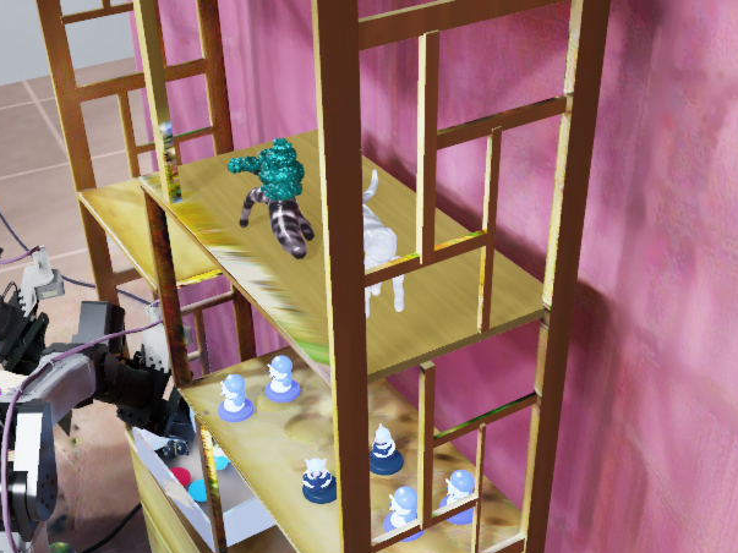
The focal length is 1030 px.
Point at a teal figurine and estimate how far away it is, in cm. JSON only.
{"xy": [275, 181], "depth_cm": 98.0}
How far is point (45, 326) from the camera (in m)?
1.471
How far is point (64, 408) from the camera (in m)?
1.194
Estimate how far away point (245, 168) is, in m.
1.012
